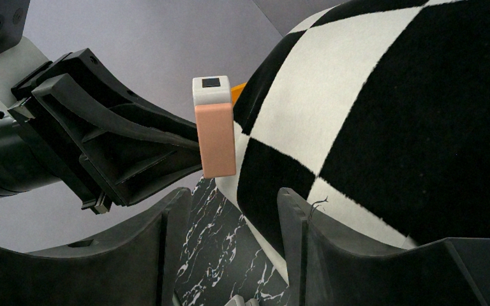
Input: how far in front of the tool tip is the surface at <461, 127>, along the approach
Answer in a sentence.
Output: I'd say 0.9 inches.
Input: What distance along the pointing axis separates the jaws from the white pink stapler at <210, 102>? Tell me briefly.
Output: 2.3 inches more.
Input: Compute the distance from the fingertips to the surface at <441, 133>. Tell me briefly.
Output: My estimate: 4.5 inches.
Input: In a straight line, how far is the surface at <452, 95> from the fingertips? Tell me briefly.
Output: 5.1 inches.
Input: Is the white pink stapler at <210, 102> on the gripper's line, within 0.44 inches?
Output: No
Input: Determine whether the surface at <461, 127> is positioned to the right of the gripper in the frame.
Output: Yes
